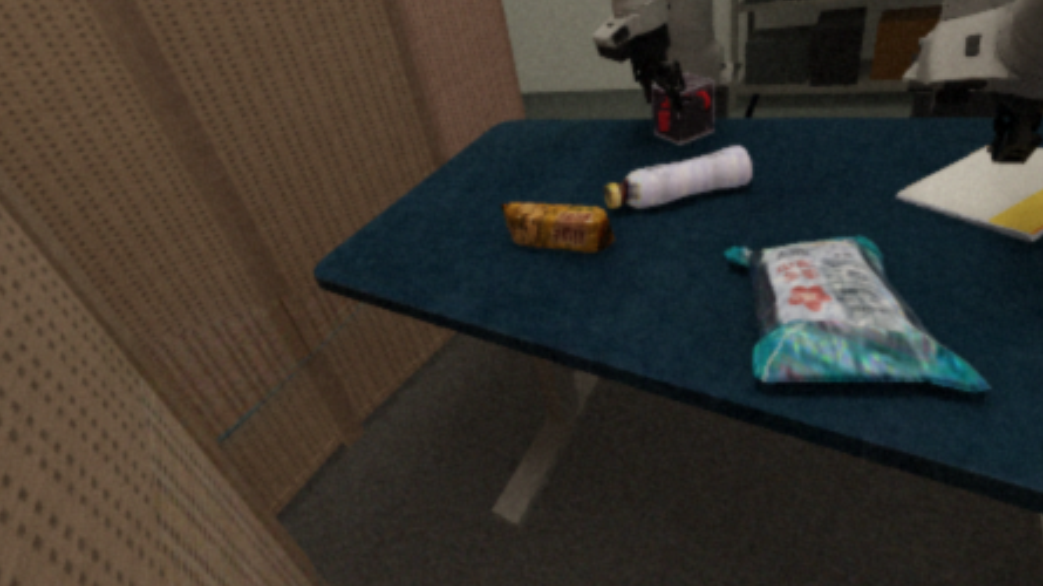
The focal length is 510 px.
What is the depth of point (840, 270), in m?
0.565
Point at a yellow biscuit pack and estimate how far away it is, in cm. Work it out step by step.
Location: (589, 221)
Edge pixels: (506, 222), (611, 231)
Apparent size = √((611 - 506)² + (231 - 222)²) = 105 px
True size ≈ 16.1 cm
Distance = focal length × true size / apparent size = 510 × 16.1 / 105 = 78.2 cm
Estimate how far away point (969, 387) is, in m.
0.446
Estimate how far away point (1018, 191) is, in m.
0.652
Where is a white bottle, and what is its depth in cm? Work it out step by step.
Location: (671, 188)
Edge pixels: (620, 194), (750, 163)
Apparent size = √((750 - 620)² + (194 - 163)²) = 134 px
True size ≈ 20.0 cm
Distance = focal length × true size / apparent size = 510 × 20.0 / 134 = 76.1 cm
